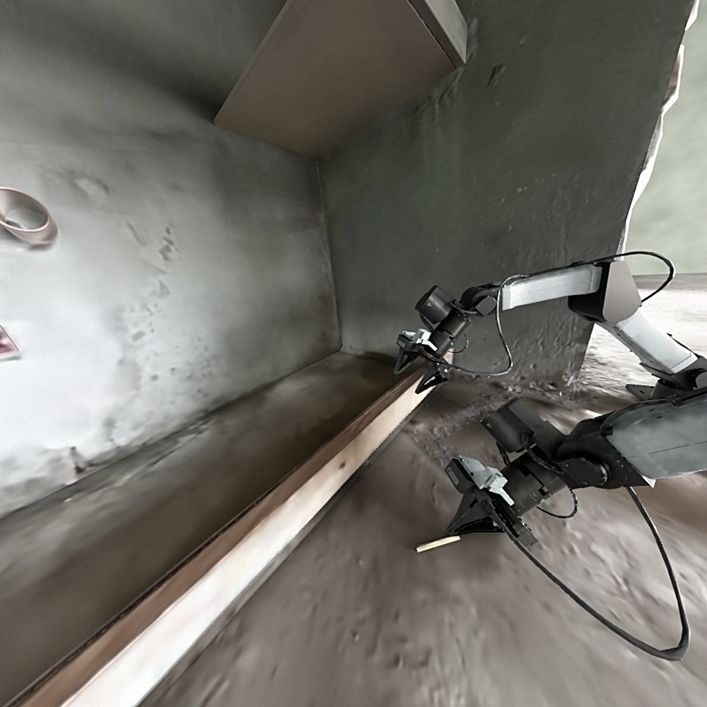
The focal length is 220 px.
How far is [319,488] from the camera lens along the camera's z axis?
388mm

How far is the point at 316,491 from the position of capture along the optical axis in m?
0.38

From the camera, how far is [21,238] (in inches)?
17.45

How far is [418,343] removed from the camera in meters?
0.48

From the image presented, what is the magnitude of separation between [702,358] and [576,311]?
0.25 meters

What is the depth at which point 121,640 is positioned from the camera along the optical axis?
22.1cm

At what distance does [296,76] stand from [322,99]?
0.338 feet

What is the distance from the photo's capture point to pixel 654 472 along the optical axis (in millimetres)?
217

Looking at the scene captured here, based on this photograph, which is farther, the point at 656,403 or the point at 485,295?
the point at 485,295

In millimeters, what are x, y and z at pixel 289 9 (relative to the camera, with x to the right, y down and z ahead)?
(-112, -601, 382)

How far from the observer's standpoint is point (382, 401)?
54.4 cm

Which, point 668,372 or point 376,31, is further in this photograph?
point 668,372

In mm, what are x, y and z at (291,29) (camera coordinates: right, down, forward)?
(-118, -613, 413)

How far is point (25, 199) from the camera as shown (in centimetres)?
40.4

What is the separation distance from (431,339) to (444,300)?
0.09 m

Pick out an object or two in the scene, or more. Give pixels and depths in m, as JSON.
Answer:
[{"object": "short pipe stub", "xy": [9, 202], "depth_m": 0.410}, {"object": "long reddish-brown board", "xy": [152, 637], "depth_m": 0.231}]

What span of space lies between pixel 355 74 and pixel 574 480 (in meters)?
0.91

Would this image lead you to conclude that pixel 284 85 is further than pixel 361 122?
No
